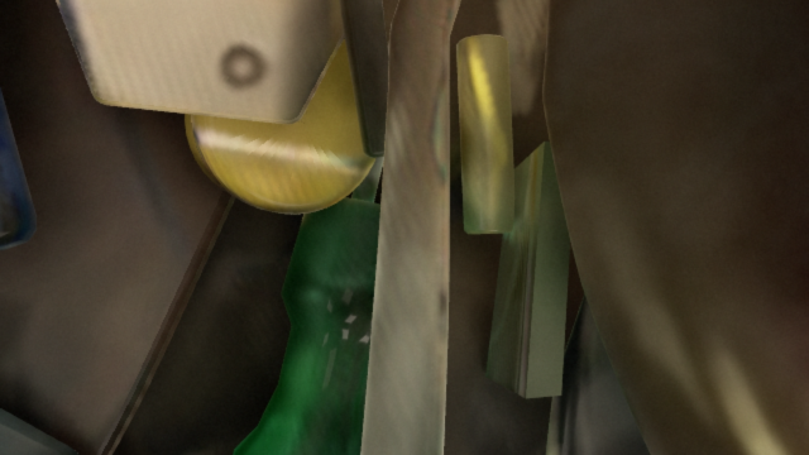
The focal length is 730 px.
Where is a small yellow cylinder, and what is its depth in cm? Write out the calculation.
Location: (484, 105)
Edges: (482, 35), (490, 233)
Apparent size = sqrt((490 - 482)^2 + (233 - 35)^2) = 198 px
True size ≈ 4.0 cm
Distance = focal length * true size / apparent size = 730 * 4.0 / 198 = 14.7 cm
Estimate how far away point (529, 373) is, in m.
0.123
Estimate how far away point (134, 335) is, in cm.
13.4
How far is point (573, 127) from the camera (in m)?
0.114
